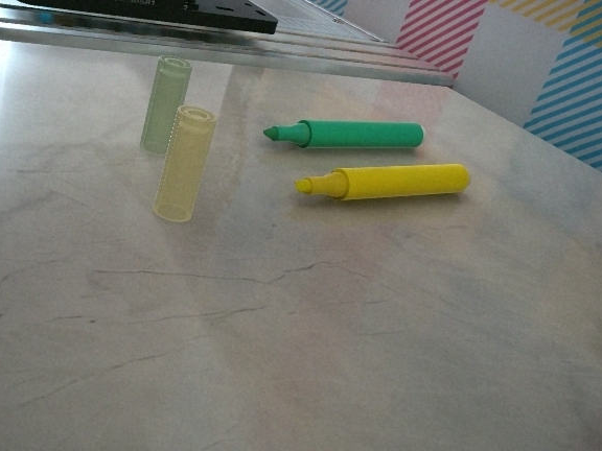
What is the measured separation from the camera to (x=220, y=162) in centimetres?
33.2

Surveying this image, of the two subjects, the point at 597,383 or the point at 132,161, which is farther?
the point at 132,161

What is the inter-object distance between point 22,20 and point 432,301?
312mm

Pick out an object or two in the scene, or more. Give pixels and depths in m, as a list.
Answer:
- green marker [391, 131]: 0.416 m
- yellow marker [447, 182]: 0.376 m

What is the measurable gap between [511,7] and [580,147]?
0.470 ft

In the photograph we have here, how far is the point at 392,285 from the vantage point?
0.912ft

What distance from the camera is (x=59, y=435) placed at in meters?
0.16

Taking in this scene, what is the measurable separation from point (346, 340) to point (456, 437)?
47mm

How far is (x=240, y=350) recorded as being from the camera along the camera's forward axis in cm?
21.3

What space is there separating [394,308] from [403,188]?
104mm

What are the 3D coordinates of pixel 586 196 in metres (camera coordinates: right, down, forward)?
(0.185, -0.019, 0.467)

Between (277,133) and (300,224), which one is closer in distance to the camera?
(300,224)

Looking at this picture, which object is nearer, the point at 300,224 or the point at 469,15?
the point at 300,224

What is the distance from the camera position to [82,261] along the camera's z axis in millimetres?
228

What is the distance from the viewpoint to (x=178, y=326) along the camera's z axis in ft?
0.70

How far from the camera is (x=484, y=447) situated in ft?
0.68

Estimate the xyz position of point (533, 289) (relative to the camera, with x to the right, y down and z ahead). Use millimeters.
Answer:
(102, 28, 315)

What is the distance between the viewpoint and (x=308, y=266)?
271mm
